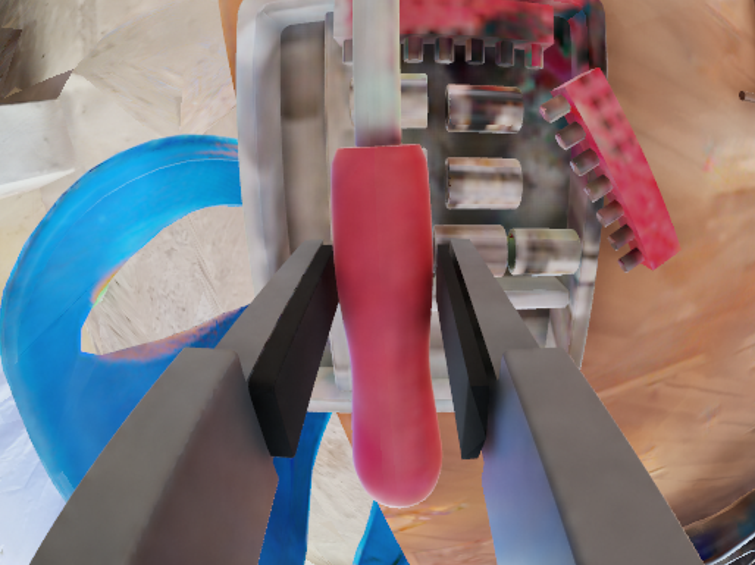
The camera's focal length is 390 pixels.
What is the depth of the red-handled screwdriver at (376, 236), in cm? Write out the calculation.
Actual size ≈ 1.7 cm
Edge pixels: (332, 238), (431, 234)
Apparent size = √((431 - 332)² + (238 - 234)²) = 99 px
Distance from the camera = focal length × actual size / apparent size = 390 × 1.7 / 99 = 6.7 cm
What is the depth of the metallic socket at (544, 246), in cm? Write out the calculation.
Actual size ≈ 1.4 cm
Edge pixels: (544, 229), (544, 274)
Apparent size = 274 - 229 = 45 px
Distance from the camera = focal length × actual size / apparent size = 390 × 1.4 / 45 = 12.1 cm
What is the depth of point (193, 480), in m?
0.024
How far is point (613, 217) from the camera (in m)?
0.109
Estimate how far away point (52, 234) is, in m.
0.129
